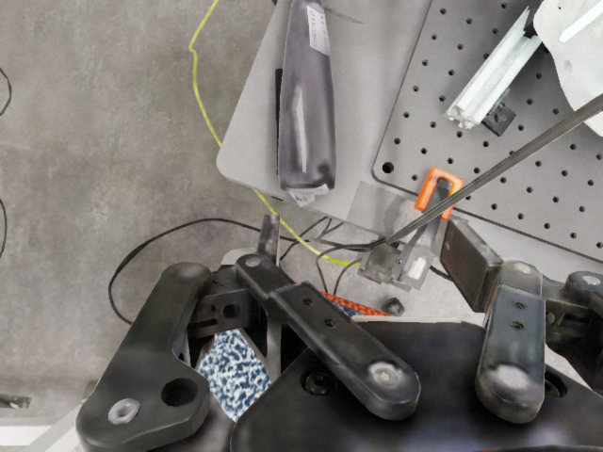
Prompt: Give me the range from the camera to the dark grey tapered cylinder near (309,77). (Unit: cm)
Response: 30.5 centimetres

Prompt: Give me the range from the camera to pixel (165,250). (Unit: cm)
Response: 107.2 centimetres

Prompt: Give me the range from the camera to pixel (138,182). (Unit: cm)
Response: 107.7 centimetres

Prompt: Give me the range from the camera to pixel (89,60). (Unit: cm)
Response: 108.7 centimetres

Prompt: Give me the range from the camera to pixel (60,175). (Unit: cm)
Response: 107.0 centimetres

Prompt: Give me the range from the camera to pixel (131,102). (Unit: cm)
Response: 108.6 centimetres

